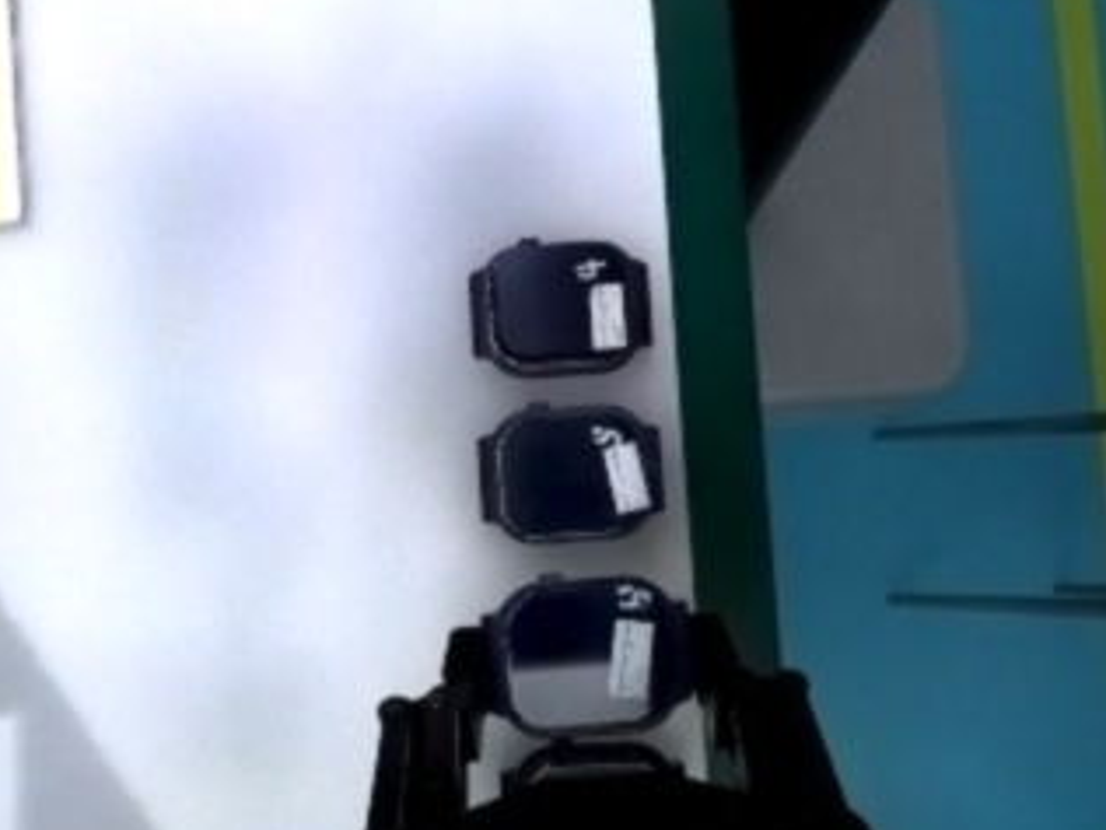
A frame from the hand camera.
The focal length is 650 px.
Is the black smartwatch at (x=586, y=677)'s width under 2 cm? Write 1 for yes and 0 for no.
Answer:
0
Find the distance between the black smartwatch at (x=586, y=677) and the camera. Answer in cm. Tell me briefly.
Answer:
Close to 17.0 cm.
